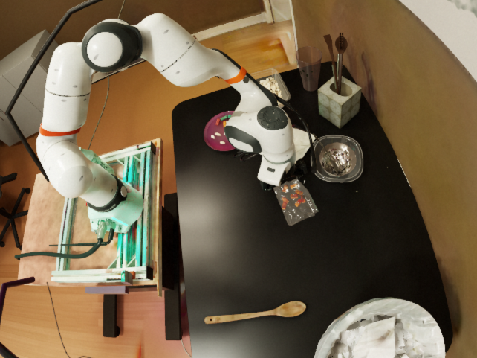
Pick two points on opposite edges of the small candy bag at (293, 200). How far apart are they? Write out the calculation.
Actual size ~ 10.1 cm
Edges: (280, 207), (309, 194)
Size in the image = sqrt((309 - 280)**2 + (207 - 194)**2) = 32 px
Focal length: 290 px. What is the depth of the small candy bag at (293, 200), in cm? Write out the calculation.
Depth = focal length * actual size / size in the image = 290 * 10.1 / 32 = 91.5 cm
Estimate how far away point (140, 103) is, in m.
2.437
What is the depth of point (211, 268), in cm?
87.3
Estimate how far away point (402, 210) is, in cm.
73.9
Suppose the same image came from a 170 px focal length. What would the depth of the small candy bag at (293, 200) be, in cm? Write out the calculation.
Depth = focal length * actual size / size in the image = 170 * 10.1 / 32 = 53.7 cm
